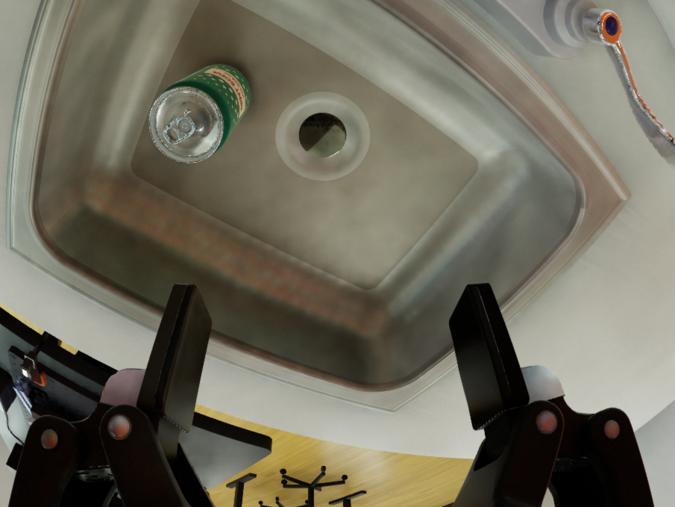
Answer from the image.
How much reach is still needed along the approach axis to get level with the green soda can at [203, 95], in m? approximately 0.144 m
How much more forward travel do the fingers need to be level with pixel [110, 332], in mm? approximately 91 mm
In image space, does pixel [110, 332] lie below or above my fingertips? below
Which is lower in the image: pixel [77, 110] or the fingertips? the fingertips
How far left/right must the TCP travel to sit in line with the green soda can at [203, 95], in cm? left by 7.7 cm
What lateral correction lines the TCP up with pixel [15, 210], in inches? left by 10.8 in
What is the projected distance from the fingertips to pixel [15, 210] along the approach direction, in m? approximately 0.115 m
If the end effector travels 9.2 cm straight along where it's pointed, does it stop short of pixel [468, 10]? yes
